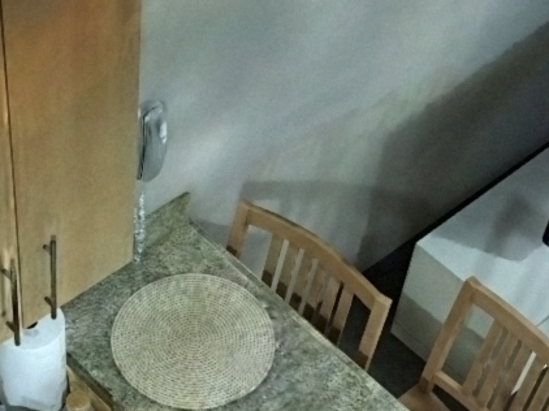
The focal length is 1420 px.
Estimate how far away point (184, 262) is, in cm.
345.6
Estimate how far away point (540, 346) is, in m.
3.23
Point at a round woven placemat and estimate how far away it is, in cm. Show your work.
Pixel: (198, 328)
Endpoints: (110, 341), (275, 341)
Size in the image = 275 - 110 = 165 px
Actual size ≈ 38.4 cm
Depth = focal length · actual size / size in the image = 1420 · 38.4 / 165 = 330.5 cm
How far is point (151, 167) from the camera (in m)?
3.17
